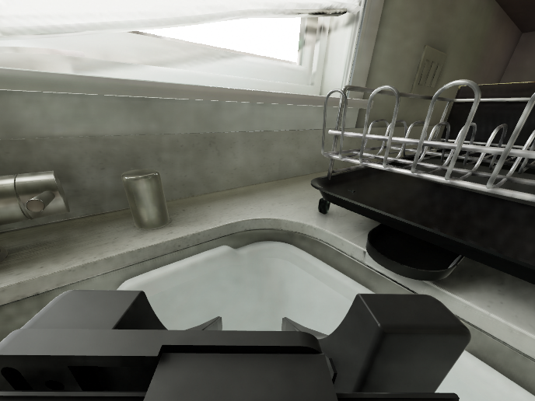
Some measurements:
What two moves in the plane at right angles to the fingers would put the TCP in line with the metal air gap cap at 152,198? Use inches. Reply in plain English.
Needs 5 inches to the left and 2 inches up to point at the metal air gap cap at 152,198.

hmm, the metal dish rack at 415,173... left of my hand or right? Reply in plain English.
Right!

pointing at the silver tap handle at 45,186: required horizontal and vertical move
Use inches. Reply in plain English.
That's 8 inches to the left and 3 inches up.

